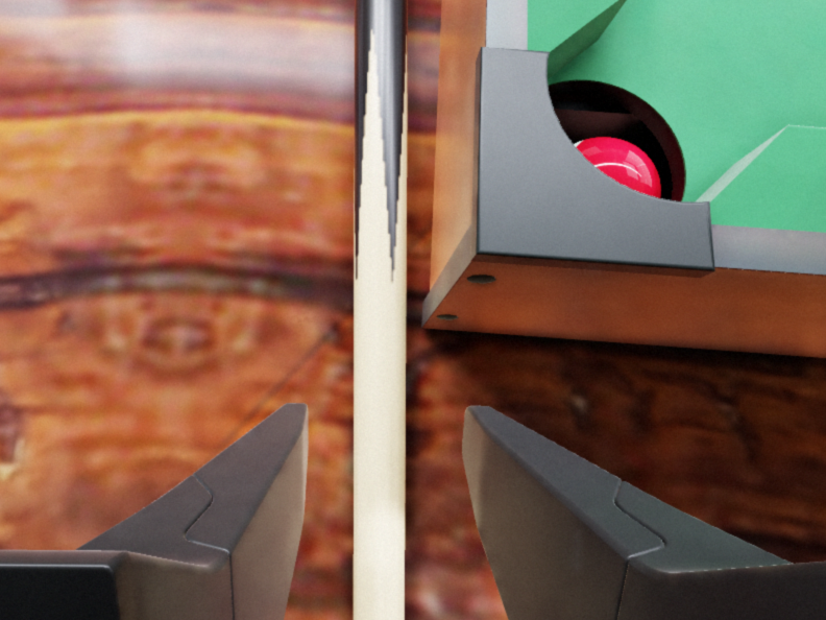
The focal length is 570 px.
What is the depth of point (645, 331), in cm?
14.7
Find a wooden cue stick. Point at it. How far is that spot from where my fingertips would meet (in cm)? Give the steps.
Where the fingertips would meet: pixel (385, 432), depth ~ 10.9 cm
Wooden cue stick: pixel (373, 50), depth ~ 16.8 cm
Forward = object depth - fingertip depth = 16.8 - 10.9 = 5.9 cm
Right of the fingertips ~ 0.1 cm
Down from the fingertips ~ -9.8 cm
Total distance = sqrt(forward**2 + right**2 + down**2) = sqrt(5.9**2 + 0.1**2 + (-9.8)**2) = 11.4 cm
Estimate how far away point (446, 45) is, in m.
0.16
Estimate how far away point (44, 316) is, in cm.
16.5
